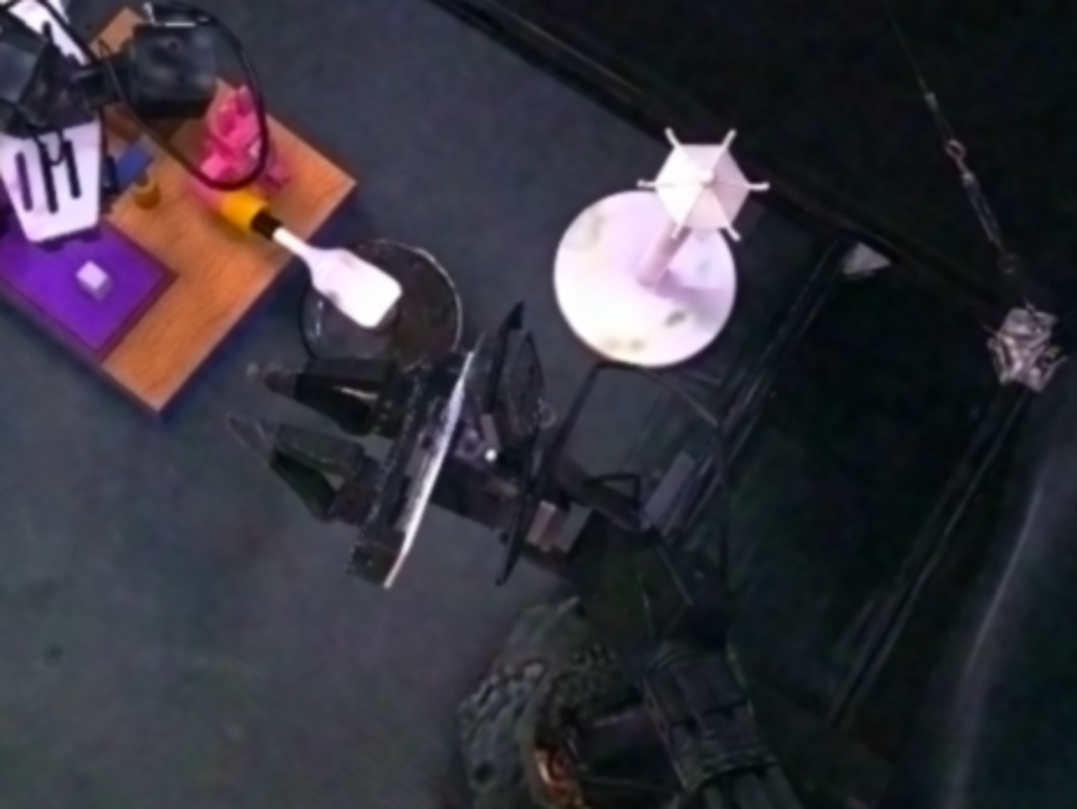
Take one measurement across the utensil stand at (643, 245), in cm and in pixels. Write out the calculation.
Actual span ≈ 13.0 cm
Edges: (573, 223), (736, 275)
Apparent span = √((736 − 573)² + (275 − 223)²) = 171 px
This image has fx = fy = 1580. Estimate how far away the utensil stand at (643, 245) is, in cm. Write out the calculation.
Distance from the camera = focal length × actual span ÷ apparent span = 1580 × 13.0 ÷ 171 = 120.1 cm
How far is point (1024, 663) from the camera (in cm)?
93.7
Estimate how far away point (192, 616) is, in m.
1.11
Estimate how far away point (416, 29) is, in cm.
123.2
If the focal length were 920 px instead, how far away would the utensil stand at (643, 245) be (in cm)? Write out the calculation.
Distance from the camera = focal length × actual span ÷ apparent span = 920 × 13.0 ÷ 171 = 69.9 cm
